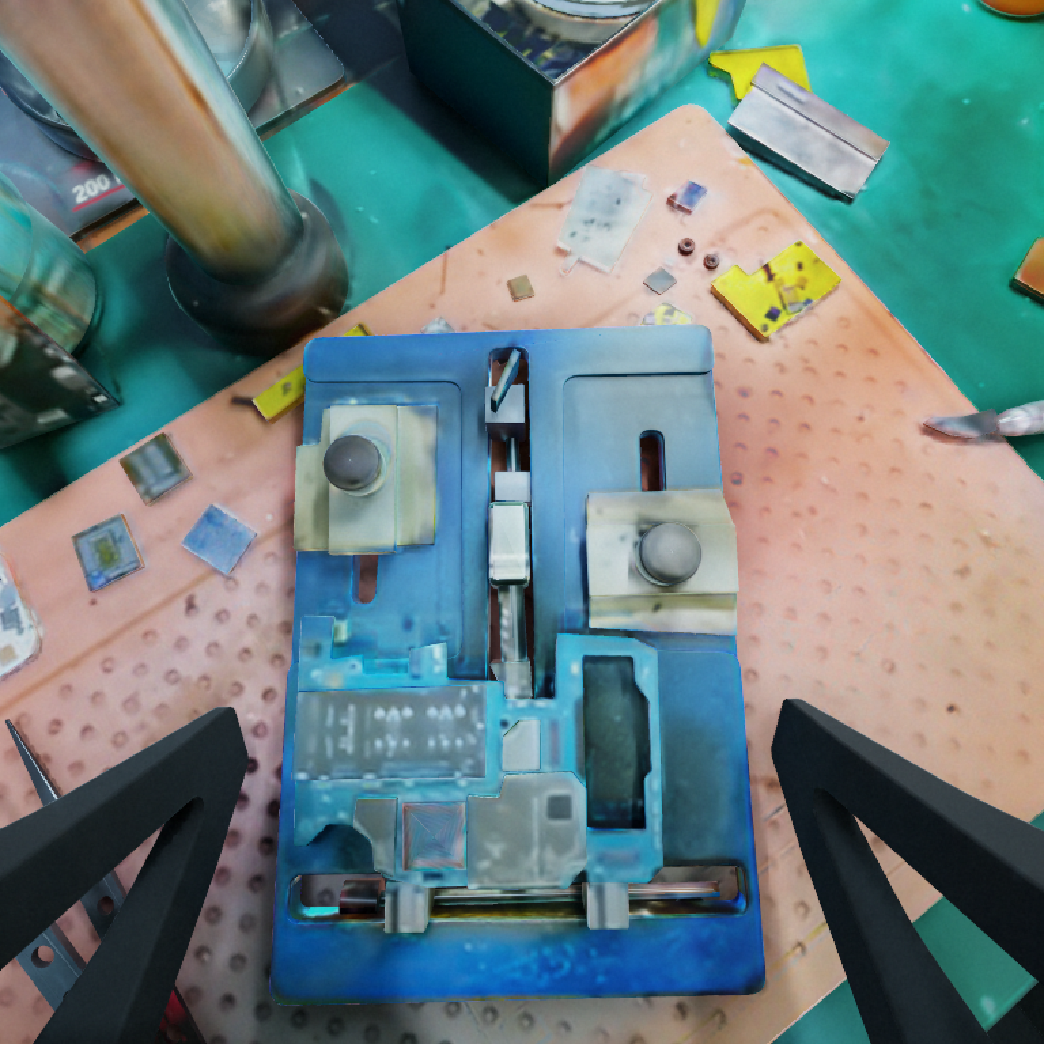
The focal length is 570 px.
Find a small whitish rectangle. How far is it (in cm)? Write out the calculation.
Position in the image: (608, 212)
Edge pixels: (569, 211), (632, 235)
Apparent span = sqrt((632 - 569)**2 + (235 - 211)**2) = 67 px
Physical span ~ 1.6 cm
Distance from the camera = focal length * physical span / apparent span = 570 * 1.6 / 67 = 13.6 cm
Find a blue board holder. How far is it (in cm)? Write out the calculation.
Position in the image: (428, 712)
Edge pixels: (502, 330), (517, 1000)
Apparent span = sqrt((517 - 502)**2 + (1000 - 330)**2) = 670 px
Physical span ~ 13.1 cm
Distance from the camera = focal length * physical span / apparent span = 570 * 13.1 / 670 = 11.1 cm
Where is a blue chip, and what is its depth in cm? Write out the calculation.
Position in the image: (214, 529)
Edge pixels: (195, 523), (243, 555)
Apparent span = sqrt((243 - 195)**2 + (555 - 523)**2) = 58 px
Physical span ~ 1.3 cm
Distance from the camera = focal length * physical span / apparent span = 570 * 1.3 / 58 = 12.8 cm
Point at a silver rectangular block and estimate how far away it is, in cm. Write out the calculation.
Position in the image: (766, 105)
Edge pixels: (746, 93), (871, 171)
Apparent span = sqrt((871 - 746)**2 + (171 - 93)**2) = 147 px
Physical span ~ 3.8 cm
Distance from the camera = focal length * physical span / apparent span = 570 * 3.8 / 147 = 14.7 cm
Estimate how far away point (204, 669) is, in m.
0.12
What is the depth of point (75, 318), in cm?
13.4
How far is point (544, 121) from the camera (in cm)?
12.8
